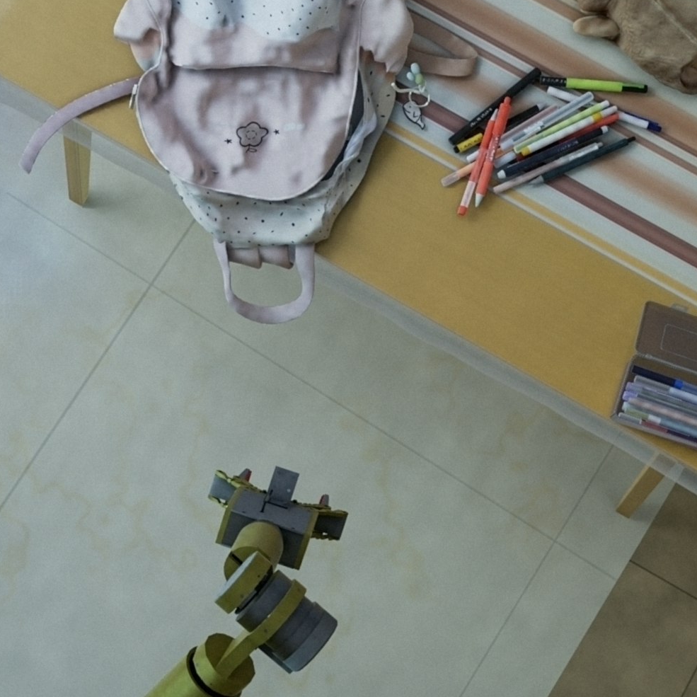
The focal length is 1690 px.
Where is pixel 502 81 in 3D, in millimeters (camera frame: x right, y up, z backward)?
(197, 342, -2159)

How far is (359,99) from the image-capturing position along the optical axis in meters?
2.15

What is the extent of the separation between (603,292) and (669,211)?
0.14m

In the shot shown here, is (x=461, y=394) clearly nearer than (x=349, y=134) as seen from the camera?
No

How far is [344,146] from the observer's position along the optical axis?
213.6cm

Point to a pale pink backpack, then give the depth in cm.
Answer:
(253, 66), 210.4 cm

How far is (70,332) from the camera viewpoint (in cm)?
284.4

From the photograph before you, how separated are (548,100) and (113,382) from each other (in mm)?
1010

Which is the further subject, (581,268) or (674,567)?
(674,567)

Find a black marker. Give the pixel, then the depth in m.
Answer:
[490,108], 2.140 m

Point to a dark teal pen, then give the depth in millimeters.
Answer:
(583, 161), 2134 millimeters

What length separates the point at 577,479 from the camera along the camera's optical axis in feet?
9.28

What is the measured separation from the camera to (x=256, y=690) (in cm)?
275.4

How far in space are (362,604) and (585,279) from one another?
2.887ft

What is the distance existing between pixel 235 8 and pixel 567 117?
1.458ft

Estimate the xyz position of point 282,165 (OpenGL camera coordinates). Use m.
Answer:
(-0.082, 0.226, -2.088)

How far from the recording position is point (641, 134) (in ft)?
7.06

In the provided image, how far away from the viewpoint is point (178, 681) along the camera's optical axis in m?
1.62

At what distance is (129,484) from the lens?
280.4 centimetres
